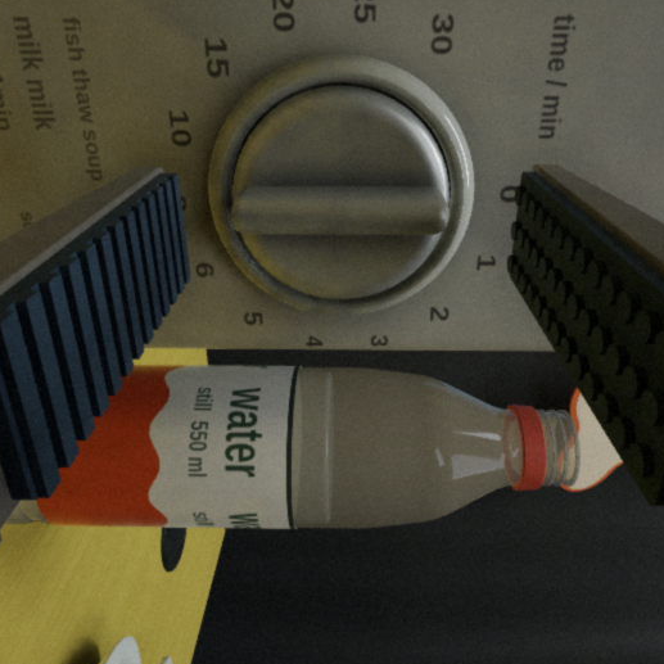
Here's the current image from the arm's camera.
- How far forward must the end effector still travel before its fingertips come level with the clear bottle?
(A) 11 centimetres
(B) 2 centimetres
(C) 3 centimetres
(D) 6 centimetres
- D
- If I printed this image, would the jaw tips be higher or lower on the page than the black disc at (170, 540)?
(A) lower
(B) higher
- B
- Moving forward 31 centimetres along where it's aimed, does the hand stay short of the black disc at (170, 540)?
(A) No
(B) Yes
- A
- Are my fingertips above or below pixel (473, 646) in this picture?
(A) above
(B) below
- A
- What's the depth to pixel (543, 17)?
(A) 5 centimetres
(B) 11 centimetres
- B
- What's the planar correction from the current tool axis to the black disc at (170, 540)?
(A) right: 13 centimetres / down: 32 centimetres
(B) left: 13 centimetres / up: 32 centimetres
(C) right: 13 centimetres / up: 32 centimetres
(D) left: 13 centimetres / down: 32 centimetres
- D
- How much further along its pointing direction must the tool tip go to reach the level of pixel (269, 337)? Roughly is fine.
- 2 centimetres
